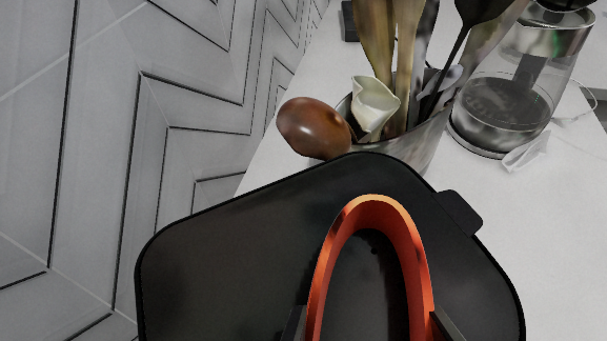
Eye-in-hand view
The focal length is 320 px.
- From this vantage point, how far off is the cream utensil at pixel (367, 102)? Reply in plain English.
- 39.3 cm from the camera.
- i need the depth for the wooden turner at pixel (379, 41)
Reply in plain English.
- The wooden turner at pixel (379, 41) sits about 37.6 cm away.
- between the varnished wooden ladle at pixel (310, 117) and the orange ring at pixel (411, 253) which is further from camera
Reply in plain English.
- the varnished wooden ladle
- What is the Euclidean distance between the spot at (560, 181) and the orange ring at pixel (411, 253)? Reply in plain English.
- They're about 51.2 cm apart.
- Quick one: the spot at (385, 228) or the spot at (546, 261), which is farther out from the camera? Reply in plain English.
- The spot at (546, 261), by depth.
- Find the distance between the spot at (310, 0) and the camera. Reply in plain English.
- I'd say 76.7 cm.
